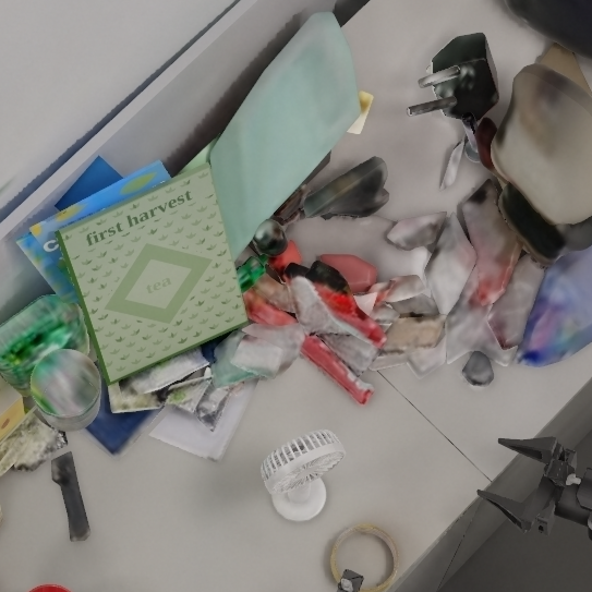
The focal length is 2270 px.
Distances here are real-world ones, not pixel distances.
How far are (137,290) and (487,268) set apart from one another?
0.493 meters

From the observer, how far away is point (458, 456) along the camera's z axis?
119.14 inches

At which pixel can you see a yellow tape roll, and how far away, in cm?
[334,568], 294.4 cm

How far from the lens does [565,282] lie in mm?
3070

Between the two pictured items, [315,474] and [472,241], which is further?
[472,241]

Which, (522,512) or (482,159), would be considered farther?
(482,159)

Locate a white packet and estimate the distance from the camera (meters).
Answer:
(169,374), 3.019 meters

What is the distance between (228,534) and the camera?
2984 millimetres

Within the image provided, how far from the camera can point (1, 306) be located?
299.8 cm

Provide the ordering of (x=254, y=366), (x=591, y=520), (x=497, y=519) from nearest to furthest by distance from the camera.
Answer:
(x=591, y=520), (x=254, y=366), (x=497, y=519)

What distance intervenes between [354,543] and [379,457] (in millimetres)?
121

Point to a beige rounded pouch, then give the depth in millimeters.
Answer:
(557, 178), 3002 millimeters

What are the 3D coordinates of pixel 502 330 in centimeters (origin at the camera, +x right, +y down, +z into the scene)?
(27.6, 4.7, 305.0)

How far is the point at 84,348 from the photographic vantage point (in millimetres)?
3021

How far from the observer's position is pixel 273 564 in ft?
9.758

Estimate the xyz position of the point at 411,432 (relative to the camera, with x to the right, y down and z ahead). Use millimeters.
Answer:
(154, 182, 3034)

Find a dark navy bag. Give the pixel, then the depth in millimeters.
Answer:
(591, 7), 3036 millimeters

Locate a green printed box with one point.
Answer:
(117, 254)

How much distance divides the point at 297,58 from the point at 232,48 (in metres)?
0.102

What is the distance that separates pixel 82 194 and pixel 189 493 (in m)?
0.427

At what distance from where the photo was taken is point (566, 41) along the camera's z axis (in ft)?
10.257

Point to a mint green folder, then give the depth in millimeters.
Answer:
(311, 84), 3090 millimeters

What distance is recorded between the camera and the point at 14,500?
2.989 metres
